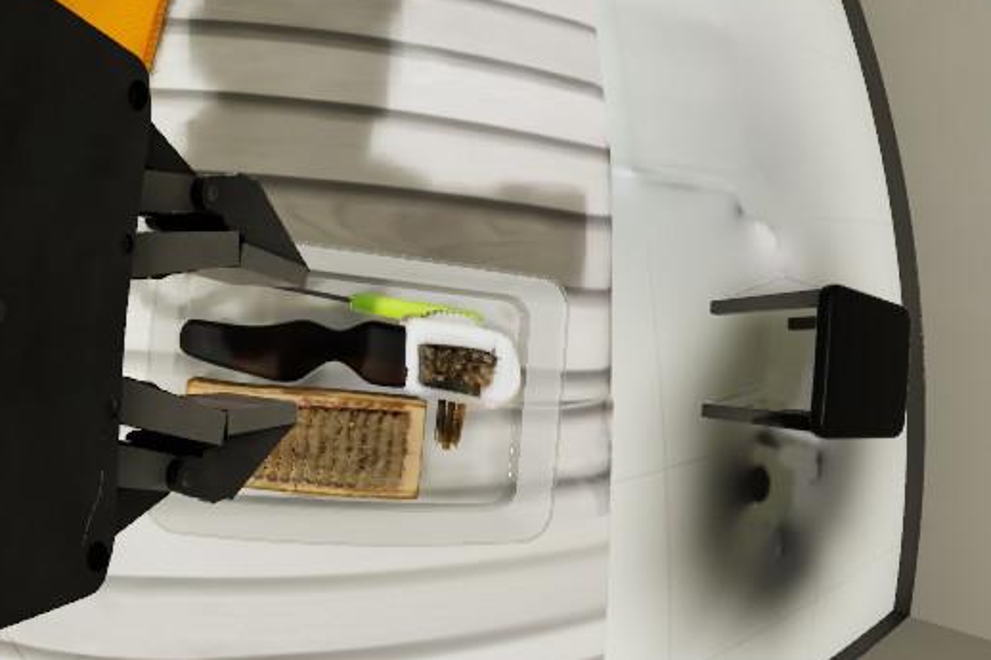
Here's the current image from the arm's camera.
1. Report the distance the dark handled shoe brush seen at x=452, y=362 lies ahead of the fingertips along the gripper's heading. Measure in metres.
about 0.10 meters
2. Compute the x-y correction (gripper frame, no approach) needed to point the gripper at the dark handled shoe brush seen at x=452, y=362. Measure in metres.
0.04 meters right, then 0.00 meters down
